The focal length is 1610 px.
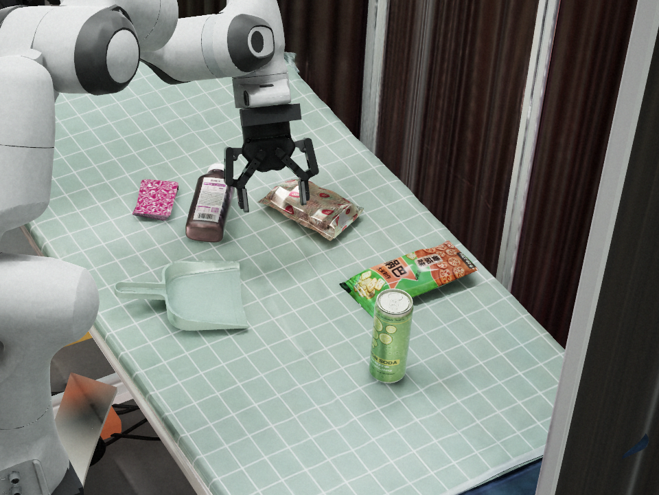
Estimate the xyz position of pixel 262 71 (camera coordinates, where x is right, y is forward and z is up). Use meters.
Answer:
(-0.102, 2.462, 0.269)

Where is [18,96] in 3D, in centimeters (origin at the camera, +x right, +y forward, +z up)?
(-38.0, 197.3, 18.5)

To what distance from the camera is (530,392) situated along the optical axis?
7.974 feet

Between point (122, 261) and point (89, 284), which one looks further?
point (122, 261)

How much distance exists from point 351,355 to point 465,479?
28.9 centimetres

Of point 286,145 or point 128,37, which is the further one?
point 286,145

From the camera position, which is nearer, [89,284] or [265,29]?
[89,284]

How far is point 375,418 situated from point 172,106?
81.9 cm

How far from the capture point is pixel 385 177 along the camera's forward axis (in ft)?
9.172

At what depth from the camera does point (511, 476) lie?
7.567 ft

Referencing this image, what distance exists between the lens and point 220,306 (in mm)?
2531

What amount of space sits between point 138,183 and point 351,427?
648 millimetres

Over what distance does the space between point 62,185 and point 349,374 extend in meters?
0.640

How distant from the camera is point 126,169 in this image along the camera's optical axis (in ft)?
9.108

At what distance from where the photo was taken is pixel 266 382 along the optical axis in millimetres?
2417

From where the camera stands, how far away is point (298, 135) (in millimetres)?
2871

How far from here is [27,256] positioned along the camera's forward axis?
2.033 metres
